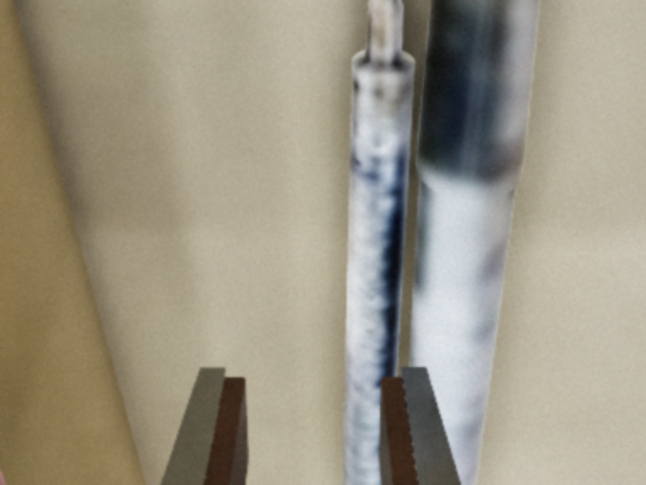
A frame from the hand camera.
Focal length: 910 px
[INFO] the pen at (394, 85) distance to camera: 0.156 m
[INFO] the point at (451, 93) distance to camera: 0.150 m
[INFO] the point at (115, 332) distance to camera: 0.207 m
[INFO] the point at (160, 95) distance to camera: 0.170 m
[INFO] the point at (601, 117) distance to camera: 0.172 m
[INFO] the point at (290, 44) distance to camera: 0.164 m
